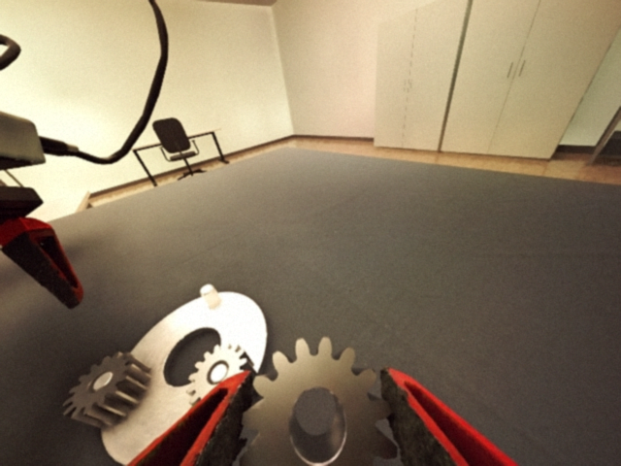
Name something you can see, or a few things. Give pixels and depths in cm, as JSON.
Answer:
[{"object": "planetary gear", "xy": [117, 395], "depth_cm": 14.4}]

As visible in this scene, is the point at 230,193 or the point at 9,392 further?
the point at 230,193

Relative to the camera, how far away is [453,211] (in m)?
0.319

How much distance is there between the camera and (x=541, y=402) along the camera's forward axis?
130mm

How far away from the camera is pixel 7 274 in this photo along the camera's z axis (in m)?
0.365

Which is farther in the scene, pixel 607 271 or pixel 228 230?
pixel 228 230

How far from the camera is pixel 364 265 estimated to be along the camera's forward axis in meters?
0.252

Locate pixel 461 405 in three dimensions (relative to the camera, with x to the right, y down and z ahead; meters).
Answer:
(0.103, 0.117, 0.135)

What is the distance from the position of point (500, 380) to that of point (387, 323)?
3.16 inches

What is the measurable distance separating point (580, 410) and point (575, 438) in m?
0.019

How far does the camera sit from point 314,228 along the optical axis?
337mm

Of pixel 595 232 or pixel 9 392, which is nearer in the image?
pixel 9 392

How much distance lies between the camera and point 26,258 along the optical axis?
14.4 cm

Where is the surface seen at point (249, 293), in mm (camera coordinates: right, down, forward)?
(-74, 74, 242)

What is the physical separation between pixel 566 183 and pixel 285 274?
1.622ft

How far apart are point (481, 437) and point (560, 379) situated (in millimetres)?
180

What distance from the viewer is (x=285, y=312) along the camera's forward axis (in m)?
0.214

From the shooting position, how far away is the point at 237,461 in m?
0.129
